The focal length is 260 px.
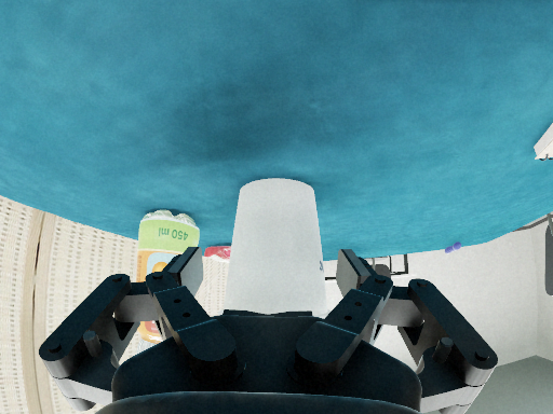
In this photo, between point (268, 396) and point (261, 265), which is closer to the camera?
point (268, 396)

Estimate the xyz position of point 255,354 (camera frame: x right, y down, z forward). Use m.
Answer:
(-0.006, 0.040, 0.064)

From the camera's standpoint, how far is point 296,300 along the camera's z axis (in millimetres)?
138

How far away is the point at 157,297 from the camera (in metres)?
0.078

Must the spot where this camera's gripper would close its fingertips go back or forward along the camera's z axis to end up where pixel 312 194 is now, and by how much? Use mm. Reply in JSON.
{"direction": "forward", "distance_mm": 25}

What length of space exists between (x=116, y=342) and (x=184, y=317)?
0.131 ft

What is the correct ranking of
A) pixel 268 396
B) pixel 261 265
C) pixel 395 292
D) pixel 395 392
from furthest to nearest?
pixel 261 265, pixel 395 292, pixel 395 392, pixel 268 396

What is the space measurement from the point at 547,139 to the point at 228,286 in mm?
217

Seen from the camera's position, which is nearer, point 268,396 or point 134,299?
point 268,396

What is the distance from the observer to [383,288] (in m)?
0.097

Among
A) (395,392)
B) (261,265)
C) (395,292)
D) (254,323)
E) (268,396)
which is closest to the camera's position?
(268,396)

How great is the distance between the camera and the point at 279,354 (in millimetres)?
64

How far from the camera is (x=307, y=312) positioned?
0.283 feet

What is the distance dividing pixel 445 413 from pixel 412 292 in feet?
0.171

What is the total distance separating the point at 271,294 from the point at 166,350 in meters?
0.081

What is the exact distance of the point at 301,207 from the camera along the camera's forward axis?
0.533ft

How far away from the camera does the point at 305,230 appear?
157mm

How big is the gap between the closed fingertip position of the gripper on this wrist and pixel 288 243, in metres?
0.016

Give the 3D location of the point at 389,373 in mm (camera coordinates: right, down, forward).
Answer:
(29, 43, 54)

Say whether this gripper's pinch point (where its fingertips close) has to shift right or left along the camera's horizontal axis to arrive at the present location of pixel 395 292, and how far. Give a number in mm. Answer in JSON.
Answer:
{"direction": "right", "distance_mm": 56}

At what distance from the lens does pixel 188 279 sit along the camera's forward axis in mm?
121

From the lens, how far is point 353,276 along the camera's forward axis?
11.7 centimetres

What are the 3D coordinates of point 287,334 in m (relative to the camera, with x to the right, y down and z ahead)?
(0.003, 0.039, 0.073)

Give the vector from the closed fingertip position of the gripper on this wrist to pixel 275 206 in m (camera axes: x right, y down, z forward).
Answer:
(0.004, -0.033, 0.005)

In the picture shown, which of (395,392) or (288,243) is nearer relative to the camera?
(395,392)

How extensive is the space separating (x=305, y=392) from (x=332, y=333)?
0.017 m

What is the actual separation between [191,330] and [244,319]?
0.075 feet
